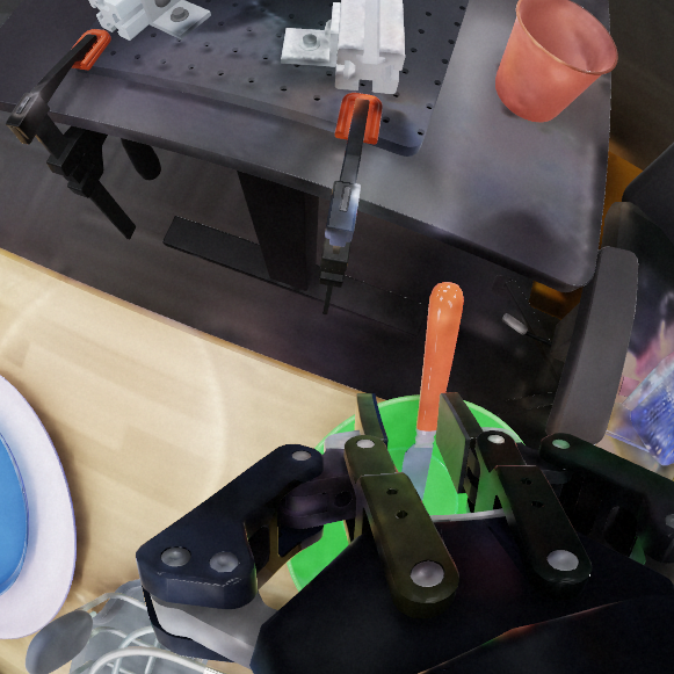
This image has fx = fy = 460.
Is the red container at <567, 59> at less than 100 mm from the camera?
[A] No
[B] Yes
[A]
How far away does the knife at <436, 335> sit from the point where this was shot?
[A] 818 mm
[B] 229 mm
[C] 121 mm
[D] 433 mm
[B]
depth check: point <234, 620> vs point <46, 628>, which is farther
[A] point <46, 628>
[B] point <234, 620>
[A]
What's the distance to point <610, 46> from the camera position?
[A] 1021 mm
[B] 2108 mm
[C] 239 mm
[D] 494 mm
[C]
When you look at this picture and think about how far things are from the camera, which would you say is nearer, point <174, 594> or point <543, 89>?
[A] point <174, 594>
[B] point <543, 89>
[A]
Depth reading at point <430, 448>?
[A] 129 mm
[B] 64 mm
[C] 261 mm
[C]
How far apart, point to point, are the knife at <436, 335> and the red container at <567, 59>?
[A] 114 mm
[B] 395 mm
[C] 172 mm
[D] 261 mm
[D]
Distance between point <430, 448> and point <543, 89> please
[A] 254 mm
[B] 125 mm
[A]
